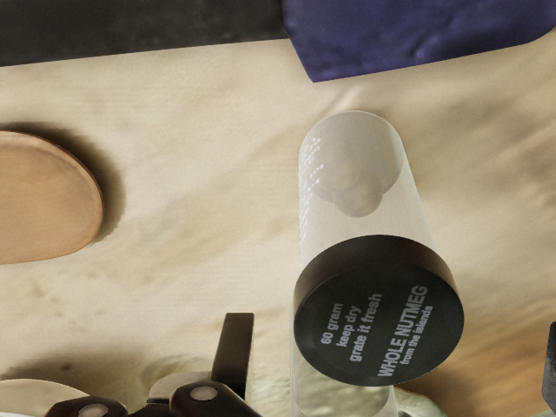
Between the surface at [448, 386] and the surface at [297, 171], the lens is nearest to the surface at [297, 171].
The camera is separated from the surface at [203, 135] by ten inches.
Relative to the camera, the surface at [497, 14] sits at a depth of nine inches.
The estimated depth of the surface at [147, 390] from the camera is fourteen inches.
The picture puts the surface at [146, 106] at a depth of ten inches.
